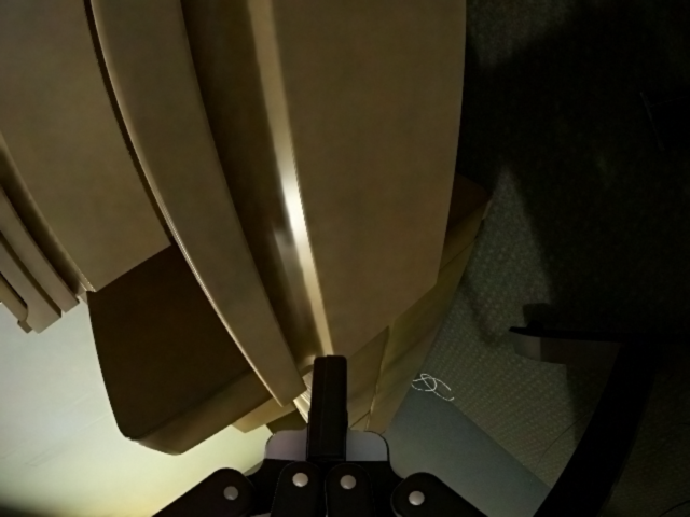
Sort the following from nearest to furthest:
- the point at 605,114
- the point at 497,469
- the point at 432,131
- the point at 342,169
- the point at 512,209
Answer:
the point at 342,169 < the point at 432,131 < the point at 605,114 < the point at 512,209 < the point at 497,469

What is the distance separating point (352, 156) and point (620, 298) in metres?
0.61

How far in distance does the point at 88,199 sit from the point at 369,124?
0.24 m

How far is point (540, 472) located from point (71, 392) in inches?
75.39

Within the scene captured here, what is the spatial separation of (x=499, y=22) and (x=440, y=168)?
1.485ft

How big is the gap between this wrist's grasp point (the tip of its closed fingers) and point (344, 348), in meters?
0.06

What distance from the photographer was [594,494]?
214 mm

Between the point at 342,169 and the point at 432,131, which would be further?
the point at 432,131

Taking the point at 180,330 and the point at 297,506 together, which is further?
the point at 180,330

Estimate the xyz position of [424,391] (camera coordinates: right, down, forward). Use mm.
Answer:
(358, 601, 1297)

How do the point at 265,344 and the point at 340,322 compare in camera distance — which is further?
the point at 340,322

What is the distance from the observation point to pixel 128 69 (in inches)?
1.81

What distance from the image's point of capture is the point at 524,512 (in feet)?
3.59

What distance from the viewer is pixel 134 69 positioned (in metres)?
0.05

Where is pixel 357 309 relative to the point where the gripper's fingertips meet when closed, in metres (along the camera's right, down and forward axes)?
(0.012, -0.015, 0.049)

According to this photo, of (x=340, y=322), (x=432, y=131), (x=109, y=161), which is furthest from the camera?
(x=109, y=161)

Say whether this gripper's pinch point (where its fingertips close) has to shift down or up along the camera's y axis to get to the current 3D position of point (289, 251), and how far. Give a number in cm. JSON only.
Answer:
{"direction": "up", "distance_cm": 4.3}

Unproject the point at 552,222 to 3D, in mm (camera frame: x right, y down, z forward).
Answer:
(384, -67, 490)

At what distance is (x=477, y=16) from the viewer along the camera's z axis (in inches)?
15.17

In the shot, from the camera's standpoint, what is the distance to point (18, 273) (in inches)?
6.60

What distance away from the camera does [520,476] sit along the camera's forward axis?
981 millimetres

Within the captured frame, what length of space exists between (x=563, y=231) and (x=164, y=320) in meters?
0.65

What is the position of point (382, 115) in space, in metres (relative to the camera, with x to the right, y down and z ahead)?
(0.013, -0.050, 0.102)

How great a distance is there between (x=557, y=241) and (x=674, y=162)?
275mm

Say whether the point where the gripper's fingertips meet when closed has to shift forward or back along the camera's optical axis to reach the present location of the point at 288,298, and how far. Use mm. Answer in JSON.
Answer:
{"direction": "forward", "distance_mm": 27}

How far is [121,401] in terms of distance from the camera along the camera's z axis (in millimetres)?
257

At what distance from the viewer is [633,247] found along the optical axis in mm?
368
